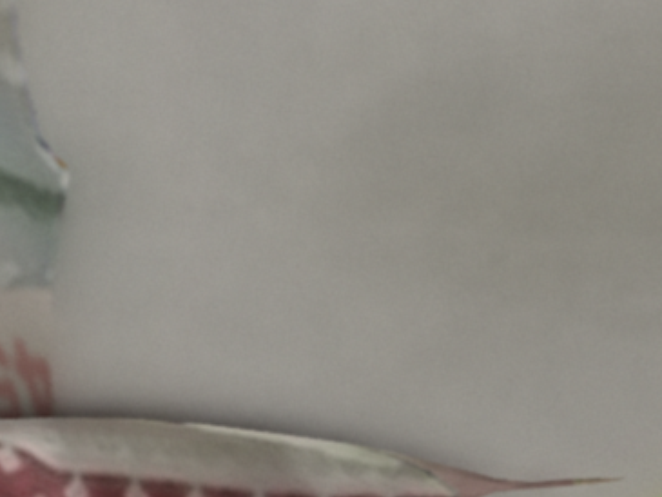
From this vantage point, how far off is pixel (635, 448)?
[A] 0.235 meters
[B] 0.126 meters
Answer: [A]
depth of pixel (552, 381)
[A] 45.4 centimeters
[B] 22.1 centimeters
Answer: [B]
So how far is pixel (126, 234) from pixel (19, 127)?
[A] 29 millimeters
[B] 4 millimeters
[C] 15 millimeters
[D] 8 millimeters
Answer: [A]
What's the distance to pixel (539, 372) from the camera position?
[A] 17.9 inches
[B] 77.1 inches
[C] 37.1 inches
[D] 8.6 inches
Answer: [D]
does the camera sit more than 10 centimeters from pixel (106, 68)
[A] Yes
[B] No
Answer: [A]
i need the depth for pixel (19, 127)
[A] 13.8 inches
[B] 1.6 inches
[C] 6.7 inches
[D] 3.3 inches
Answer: [C]
